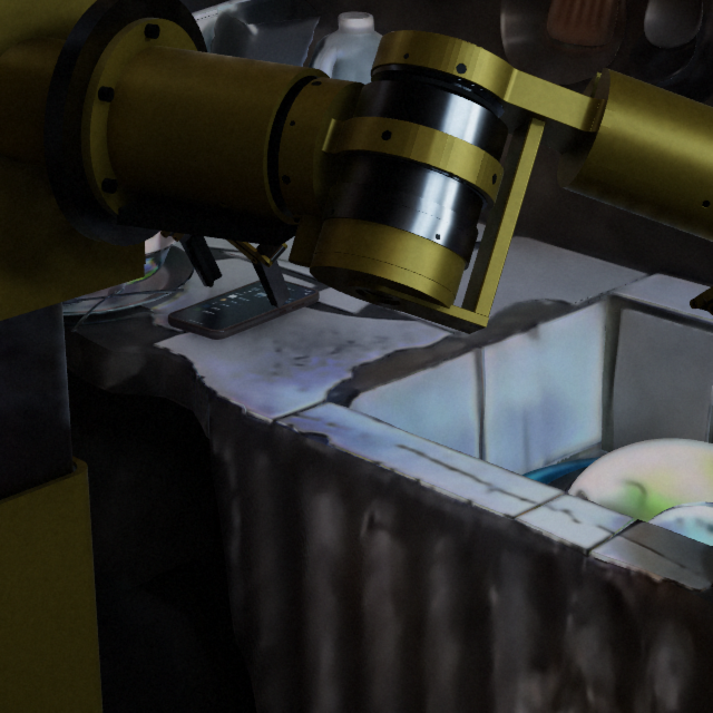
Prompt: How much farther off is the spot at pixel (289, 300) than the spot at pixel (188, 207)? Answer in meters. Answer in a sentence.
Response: The spot at pixel (289, 300) sits 0.9 m further back.

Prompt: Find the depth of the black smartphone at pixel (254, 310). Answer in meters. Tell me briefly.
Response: About 2.1 m.

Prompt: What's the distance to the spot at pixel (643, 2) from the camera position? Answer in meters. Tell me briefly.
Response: About 2.2 m from the camera.

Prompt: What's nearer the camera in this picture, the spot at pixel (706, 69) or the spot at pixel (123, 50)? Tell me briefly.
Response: Going with the spot at pixel (123, 50).

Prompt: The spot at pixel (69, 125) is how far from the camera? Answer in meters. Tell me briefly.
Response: 1.2 m from the camera.

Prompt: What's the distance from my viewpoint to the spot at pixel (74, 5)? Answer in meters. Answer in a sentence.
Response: The camera is 1.3 m from the spot at pixel (74, 5).

